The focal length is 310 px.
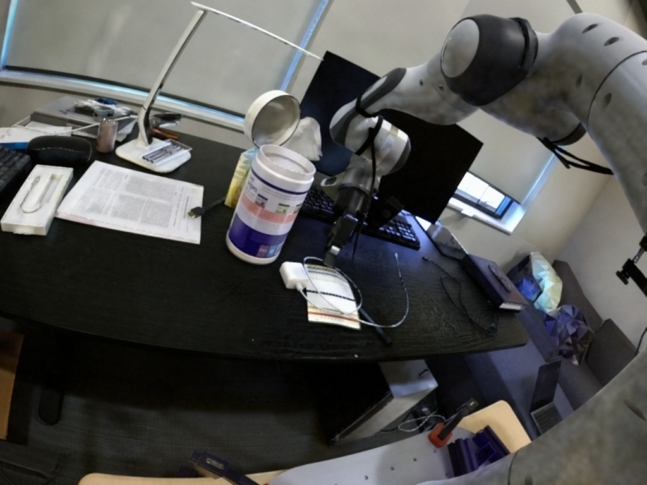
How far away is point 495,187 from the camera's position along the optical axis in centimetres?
162.7

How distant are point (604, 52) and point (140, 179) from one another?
0.78 meters

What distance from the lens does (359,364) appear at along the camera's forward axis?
93.7cm

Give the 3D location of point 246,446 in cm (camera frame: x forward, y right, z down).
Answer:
(87.9, -26.6, 70.7)

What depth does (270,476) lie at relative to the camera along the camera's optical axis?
9.83 inches

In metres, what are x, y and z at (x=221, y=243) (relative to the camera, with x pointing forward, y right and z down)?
(0.561, -0.193, 0.002)

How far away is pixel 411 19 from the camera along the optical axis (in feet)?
3.04

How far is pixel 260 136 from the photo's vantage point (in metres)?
0.51

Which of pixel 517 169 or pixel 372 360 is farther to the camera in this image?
pixel 517 169

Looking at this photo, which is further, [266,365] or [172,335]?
[266,365]

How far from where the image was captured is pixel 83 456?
56.6cm

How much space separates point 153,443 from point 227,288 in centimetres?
73.8

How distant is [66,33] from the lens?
66.3cm

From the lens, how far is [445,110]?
0.41 metres

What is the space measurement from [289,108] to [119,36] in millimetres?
878

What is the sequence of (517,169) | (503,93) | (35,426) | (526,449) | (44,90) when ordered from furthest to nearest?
(517,169) → (44,90) → (35,426) → (503,93) → (526,449)

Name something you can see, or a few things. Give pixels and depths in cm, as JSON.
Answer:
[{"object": "white printed paper", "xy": [166, 214], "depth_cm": 54.8}, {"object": "laptop", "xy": [548, 384], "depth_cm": 100.1}, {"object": "dark book", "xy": [479, 263], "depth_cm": 98.1}, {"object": "dark flat slab", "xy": [444, 245], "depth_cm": 108.2}]

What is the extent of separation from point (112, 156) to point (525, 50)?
2.685 ft
